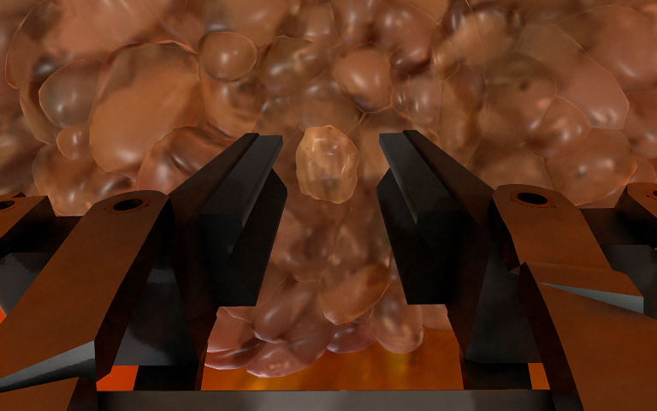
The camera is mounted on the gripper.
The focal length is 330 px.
Input: lateral delta fingertips to the point at (x=48, y=22)
Use metres. Format: JSON Positive means left.
Output: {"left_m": 0.087}
Input: With respect to the TCP, which is closer, the point at (x=466, y=23) or the point at (x=332, y=72)? Format: JSON
Output: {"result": "point at (x=332, y=72)"}
Input: How much more forward travel do the fingers need to be level with the point at (x=48, y=22) (metres)? Format: JSON
Output: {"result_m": 0.011}
Input: wrist view, how much up or down to line the jaws with the point at (x=48, y=22) (metres)? Format: JSON Count up as positive.
Output: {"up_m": 0.042}
